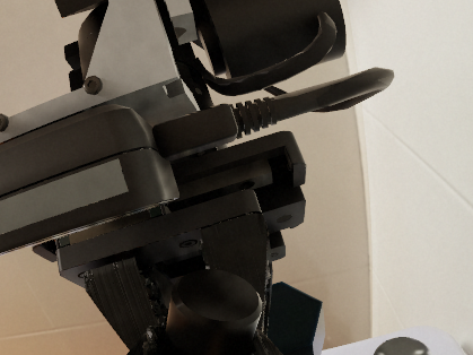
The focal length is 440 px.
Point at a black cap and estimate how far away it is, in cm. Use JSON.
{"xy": [215, 334], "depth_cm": 7.8}
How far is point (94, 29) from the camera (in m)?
0.19
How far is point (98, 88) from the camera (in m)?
0.09
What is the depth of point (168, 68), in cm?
9.2
